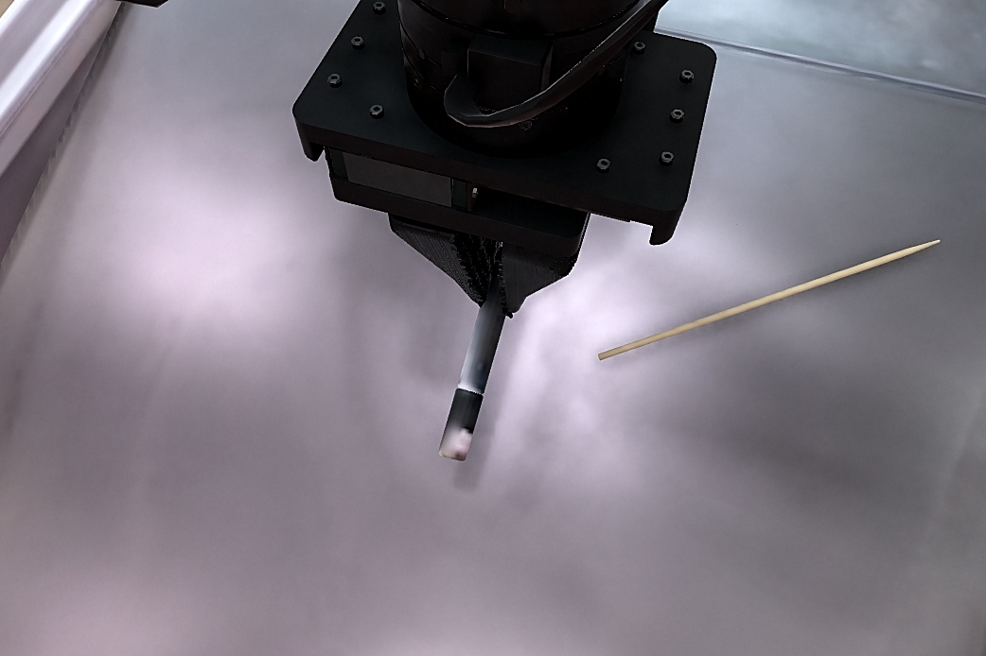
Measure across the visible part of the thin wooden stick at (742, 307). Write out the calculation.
Real size ≈ 15.0 cm
Edge pixels: (598, 357), (939, 240)
Size in the image = √((939 - 598)² + (357 - 240)²) = 361 px
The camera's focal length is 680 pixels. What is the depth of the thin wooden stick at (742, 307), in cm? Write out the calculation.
Distance from the camera = focal length × real size / size in the image = 680 × 15.0 / 361 = 28.3 cm
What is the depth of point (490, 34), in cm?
13.9
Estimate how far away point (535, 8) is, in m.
0.134
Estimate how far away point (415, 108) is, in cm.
17.3
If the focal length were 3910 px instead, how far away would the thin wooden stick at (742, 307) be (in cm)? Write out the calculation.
Distance from the camera = focal length × real size / size in the image = 3910 × 15.0 / 361 = 162.5 cm
